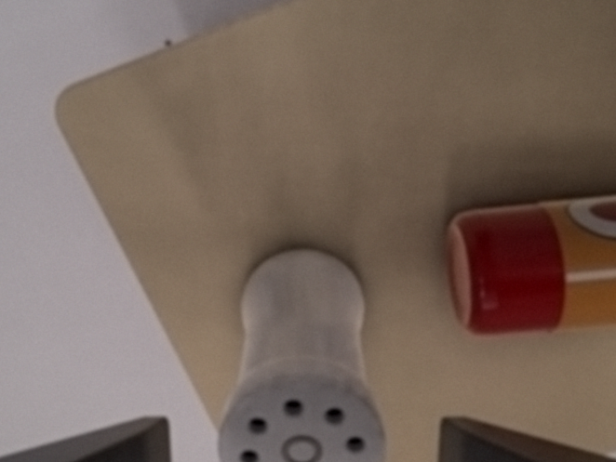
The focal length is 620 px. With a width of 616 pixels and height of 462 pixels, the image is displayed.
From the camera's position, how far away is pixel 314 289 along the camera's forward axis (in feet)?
0.444

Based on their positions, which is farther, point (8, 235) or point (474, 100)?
point (8, 235)

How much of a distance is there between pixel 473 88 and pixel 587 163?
0.109ft

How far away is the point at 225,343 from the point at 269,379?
6.2 centimetres

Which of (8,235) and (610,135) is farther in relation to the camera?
(8,235)

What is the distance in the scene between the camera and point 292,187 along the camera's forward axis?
14.7 cm

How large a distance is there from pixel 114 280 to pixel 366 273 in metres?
0.151

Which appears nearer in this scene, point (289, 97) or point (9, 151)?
point (289, 97)

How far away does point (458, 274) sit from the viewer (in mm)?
143

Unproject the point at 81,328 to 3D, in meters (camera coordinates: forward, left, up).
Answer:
(0.277, 0.103, -0.044)

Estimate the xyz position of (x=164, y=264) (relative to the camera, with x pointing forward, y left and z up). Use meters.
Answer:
(0.154, 0.036, -0.008)

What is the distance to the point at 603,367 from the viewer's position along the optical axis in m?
0.165

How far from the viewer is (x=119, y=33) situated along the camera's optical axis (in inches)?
9.12

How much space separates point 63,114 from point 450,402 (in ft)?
0.406

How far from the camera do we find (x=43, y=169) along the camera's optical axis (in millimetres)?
250

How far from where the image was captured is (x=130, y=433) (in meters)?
0.083

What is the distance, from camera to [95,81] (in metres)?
0.138
